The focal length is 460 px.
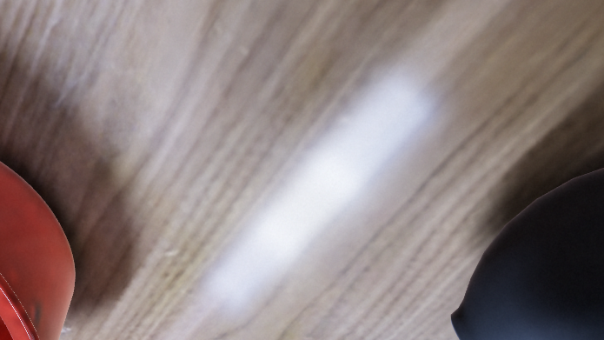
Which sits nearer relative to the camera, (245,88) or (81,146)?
(245,88)

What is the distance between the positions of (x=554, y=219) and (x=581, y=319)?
0.086 ft

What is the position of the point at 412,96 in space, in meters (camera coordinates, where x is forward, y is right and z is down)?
(0.152, 0.037, -0.024)

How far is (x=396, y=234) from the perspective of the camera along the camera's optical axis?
0.17m

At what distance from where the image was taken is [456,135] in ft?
0.50

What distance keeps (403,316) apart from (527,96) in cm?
10.1

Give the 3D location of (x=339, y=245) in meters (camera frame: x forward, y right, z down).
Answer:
(0.183, 0.015, 0.031)

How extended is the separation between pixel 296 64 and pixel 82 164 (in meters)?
0.10

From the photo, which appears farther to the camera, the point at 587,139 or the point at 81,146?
the point at 81,146

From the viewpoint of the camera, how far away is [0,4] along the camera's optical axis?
175 millimetres

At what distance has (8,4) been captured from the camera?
0.17 m

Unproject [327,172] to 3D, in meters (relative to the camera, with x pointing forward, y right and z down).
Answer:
(0.171, 0.010, 0.001)

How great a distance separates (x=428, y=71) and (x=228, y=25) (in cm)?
6.8

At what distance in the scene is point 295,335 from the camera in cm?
20.9

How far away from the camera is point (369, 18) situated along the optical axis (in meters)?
0.14

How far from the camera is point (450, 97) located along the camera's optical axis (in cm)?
14.9

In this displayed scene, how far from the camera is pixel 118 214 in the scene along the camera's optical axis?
20.4cm

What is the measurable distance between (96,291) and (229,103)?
127mm

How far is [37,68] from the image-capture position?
18.3 cm

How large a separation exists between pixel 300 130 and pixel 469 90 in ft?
0.19
